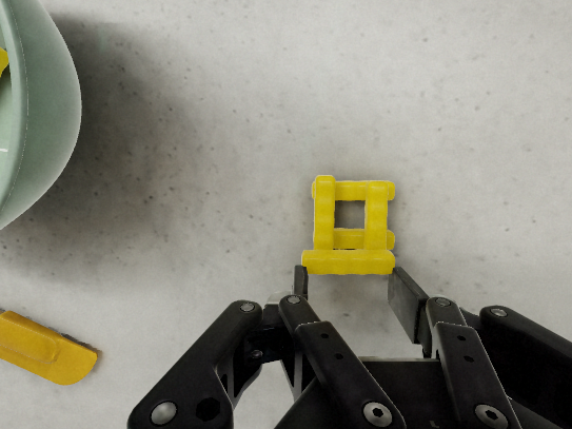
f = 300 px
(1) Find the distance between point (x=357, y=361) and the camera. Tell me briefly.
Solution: It's about 3.3 inches away.
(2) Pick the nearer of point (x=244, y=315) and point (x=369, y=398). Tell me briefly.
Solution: Going with point (x=369, y=398).
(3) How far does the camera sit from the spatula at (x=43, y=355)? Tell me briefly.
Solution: Estimated at 8.4 inches.
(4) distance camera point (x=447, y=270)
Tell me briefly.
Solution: The depth is 7.9 inches.
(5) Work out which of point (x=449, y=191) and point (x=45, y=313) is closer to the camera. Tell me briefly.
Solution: Point (x=449, y=191).
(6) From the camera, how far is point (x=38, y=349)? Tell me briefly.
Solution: Approximately 8.3 inches.
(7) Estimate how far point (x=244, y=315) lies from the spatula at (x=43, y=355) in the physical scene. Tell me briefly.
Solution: roughly 7.4 inches
